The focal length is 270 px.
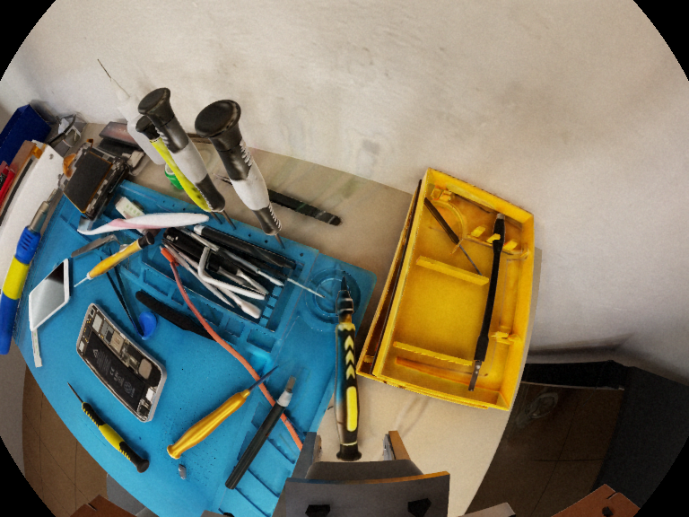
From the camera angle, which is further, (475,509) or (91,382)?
(475,509)

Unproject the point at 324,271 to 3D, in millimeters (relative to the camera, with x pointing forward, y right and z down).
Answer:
(199, -15, 10)

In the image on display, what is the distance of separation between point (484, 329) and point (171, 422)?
250 mm

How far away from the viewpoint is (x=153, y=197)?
0.21 m

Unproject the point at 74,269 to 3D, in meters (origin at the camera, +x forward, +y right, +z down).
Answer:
(0.199, -0.316, 0.013)

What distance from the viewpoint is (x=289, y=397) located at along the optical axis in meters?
0.16

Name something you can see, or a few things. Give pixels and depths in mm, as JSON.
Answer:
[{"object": "yellow tool case", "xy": [441, 300], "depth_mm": 169}, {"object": "gold handled screwdriver", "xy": [194, 431], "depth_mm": 146}, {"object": "yellow black screwdriver", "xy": [349, 402], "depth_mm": 154}, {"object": "open silver phone", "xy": [109, 341], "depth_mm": 171}, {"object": "needle pick", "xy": [261, 265], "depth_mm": 194}]

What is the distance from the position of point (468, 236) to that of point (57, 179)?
1.799 ft

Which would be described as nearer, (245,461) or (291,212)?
(245,461)

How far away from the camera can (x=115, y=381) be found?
0.16 m

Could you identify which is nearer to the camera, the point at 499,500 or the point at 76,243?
the point at 76,243

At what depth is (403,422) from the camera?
16.7cm

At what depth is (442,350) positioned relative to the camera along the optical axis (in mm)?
159

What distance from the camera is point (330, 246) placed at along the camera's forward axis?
0.21 metres

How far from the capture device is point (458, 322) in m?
0.16

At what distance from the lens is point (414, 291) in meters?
0.17

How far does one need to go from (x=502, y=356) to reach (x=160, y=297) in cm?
27.3

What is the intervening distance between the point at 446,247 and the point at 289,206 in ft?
0.42
